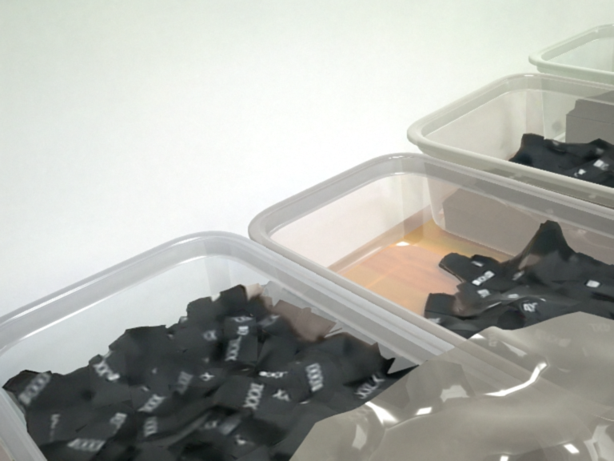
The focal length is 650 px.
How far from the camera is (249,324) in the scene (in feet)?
0.833

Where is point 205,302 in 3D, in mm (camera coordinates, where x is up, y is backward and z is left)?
(-29, -260, 41)

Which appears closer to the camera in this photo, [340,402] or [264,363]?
[340,402]

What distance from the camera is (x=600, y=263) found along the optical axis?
266mm

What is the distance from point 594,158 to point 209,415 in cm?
27.2

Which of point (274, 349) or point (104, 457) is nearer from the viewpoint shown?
point (104, 457)

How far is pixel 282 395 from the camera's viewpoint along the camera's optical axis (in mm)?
211

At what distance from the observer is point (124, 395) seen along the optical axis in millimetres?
219

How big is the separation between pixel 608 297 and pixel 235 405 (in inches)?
5.93

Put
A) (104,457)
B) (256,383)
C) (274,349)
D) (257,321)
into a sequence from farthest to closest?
(257,321), (274,349), (256,383), (104,457)

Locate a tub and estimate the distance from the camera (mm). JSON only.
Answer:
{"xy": [598, 59], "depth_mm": 449}

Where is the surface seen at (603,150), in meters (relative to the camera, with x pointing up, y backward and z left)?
(0.045, -0.365, -0.167)

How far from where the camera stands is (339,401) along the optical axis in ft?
0.658

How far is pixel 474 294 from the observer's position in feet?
0.960

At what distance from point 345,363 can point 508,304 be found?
79mm

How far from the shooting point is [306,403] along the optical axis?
204 mm

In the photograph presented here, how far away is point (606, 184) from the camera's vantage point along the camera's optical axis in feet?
1.144

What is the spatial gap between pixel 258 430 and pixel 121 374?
2.38 inches
